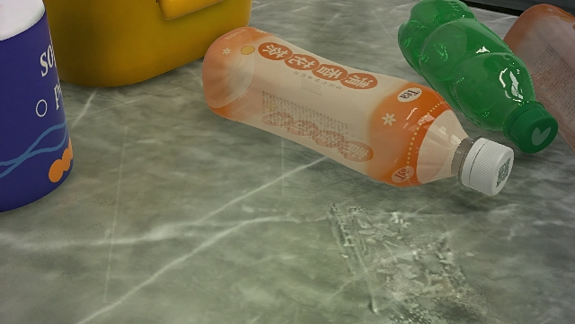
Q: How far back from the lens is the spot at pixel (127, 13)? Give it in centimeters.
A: 55.0 cm
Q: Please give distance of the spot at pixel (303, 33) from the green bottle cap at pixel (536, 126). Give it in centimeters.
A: 26.3 cm
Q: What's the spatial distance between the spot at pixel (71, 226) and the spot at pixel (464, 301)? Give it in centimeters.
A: 22.9 cm
